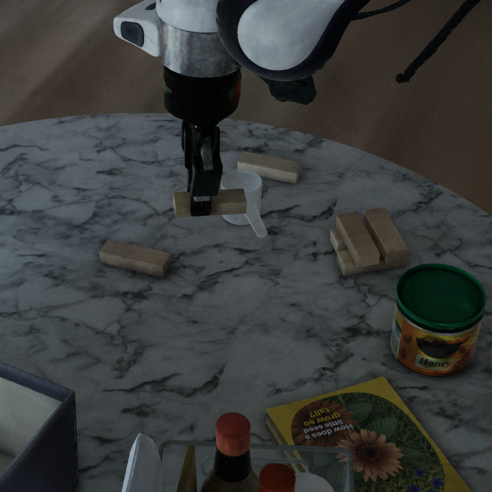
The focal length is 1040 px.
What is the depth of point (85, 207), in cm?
121.5
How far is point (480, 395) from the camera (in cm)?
100.2
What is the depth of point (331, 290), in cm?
111.3
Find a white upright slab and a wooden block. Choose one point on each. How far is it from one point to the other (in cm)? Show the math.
White upright slab: at (145, 478), depth ≈ 64.2 cm
Wooden block: at (134, 258), depth ≈ 112.3 cm
Offset in the image plane ≈ 14.3 cm
Depth offset = 112.3 − 64.2 = 48.1 cm
Total distance = √(offset in the image plane² + depth offset²) = √(14.3² + 48.1²) = 50.2 cm
